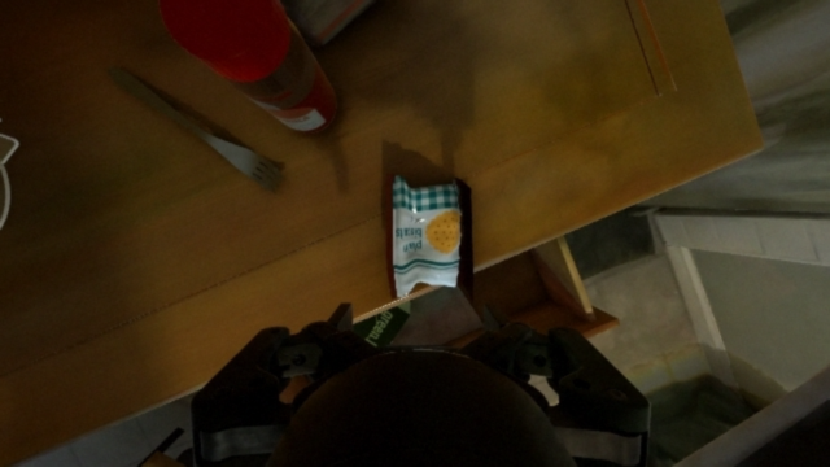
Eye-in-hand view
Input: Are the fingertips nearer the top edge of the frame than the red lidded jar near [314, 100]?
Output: No.
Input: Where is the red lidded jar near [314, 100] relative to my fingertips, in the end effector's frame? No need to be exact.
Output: Left 7 centimetres, up 15 centimetres, forward 2 centimetres.
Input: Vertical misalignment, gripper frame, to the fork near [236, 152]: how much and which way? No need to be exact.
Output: Up 12 centimetres.
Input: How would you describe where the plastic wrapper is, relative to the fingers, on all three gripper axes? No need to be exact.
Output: Right 2 centimetres, up 6 centimetres, forward 5 centimetres.
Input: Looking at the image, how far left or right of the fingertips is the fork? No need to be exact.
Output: Left 16 centimetres.
